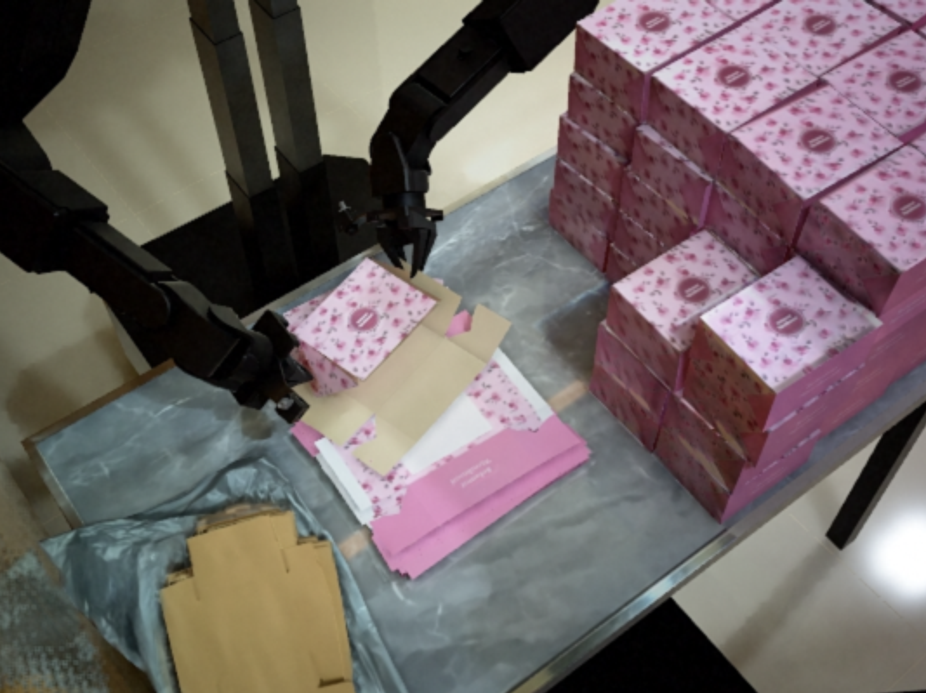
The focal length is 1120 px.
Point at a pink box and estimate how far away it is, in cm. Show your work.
Pixel: (709, 94)
Opposite edges: (669, 142), (771, 45)
Span in the image = √((771 − 669)² + (142 − 45)²) = 141 px
Real span ≈ 15.7 cm
Depth = focal length × real span / span in the image = 1120 × 15.7 / 141 = 124.7 cm
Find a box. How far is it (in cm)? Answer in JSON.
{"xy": [621, 139], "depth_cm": 135.6}
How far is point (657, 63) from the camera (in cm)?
126.0
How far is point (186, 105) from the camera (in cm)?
282.3
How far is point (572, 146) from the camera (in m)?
1.43
